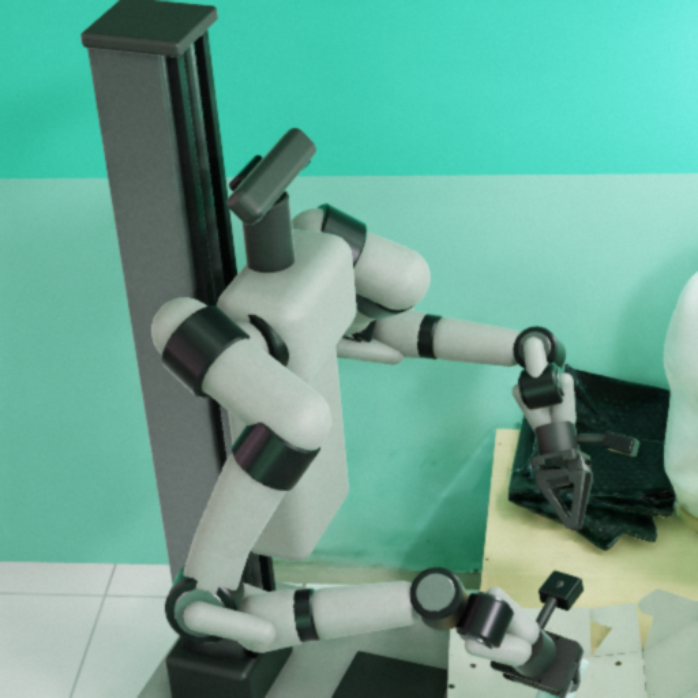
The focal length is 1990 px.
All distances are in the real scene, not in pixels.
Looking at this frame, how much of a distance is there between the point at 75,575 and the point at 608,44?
132.4 centimetres

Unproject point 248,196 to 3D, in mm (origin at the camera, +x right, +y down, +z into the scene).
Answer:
(-116, -176, 2300)

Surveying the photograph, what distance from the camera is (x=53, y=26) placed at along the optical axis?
2.883m

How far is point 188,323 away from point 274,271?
0.145 metres

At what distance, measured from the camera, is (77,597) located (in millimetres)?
3369

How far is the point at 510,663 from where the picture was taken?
238.0 cm

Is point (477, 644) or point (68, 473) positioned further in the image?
point (68, 473)

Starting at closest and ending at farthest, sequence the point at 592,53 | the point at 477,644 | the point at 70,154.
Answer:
the point at 477,644
the point at 592,53
the point at 70,154

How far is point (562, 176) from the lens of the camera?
2.918 m

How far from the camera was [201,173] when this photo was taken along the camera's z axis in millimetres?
2404

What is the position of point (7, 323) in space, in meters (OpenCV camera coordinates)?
(-0.546, -0.040, 3.184)

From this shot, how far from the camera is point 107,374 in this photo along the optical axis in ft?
10.550

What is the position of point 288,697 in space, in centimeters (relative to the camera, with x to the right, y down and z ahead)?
(-8.6, 49.6, 283.9)

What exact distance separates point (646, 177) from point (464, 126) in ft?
0.909

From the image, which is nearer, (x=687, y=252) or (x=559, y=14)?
(x=559, y=14)

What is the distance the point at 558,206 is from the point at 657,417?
368 millimetres

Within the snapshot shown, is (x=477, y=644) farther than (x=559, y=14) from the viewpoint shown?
No

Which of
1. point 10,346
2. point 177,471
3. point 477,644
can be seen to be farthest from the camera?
point 10,346

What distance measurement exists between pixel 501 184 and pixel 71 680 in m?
1.056

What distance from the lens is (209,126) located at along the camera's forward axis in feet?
7.882

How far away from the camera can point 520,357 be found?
9.111 ft

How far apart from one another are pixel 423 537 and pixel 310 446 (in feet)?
3.482

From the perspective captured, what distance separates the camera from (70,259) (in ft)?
10.178
